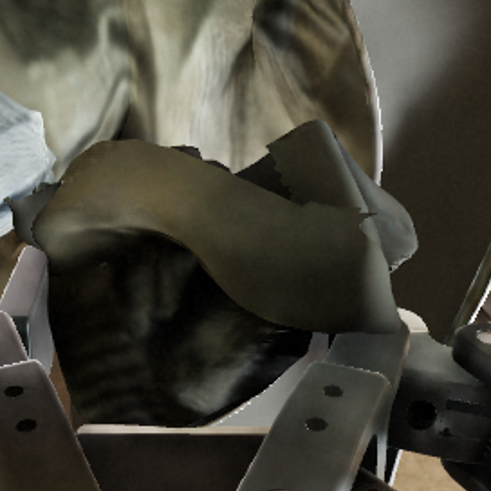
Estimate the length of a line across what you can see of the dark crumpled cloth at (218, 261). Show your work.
Physical span ≈ 7.6 cm
Edges: (48, 318), (396, 202)
Apparent span = sqrt((396 - 48)^2 + (318 - 202)^2) = 367 px
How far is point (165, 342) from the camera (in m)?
0.171
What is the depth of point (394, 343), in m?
0.141
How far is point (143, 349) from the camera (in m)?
0.171
